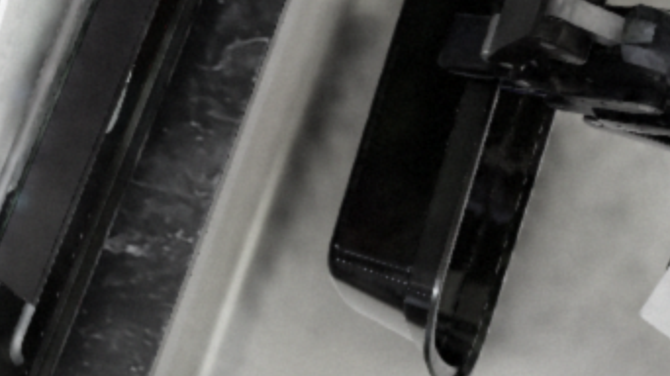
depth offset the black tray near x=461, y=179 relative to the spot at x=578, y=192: -17.4 cm
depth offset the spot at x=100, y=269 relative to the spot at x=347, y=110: -15.4 cm
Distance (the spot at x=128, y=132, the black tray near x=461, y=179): 12.6 cm
